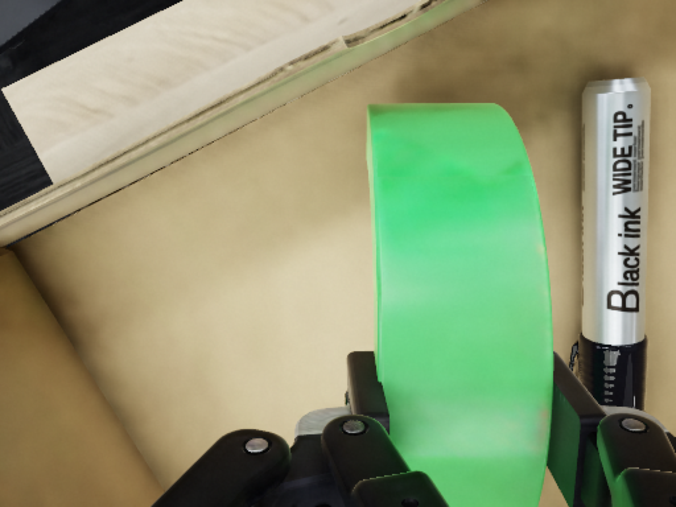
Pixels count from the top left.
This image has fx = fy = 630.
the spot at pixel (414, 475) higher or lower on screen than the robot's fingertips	lower
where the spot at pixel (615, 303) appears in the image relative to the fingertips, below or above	above
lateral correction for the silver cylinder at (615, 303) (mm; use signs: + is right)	66
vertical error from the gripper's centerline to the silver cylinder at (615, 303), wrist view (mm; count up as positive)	5
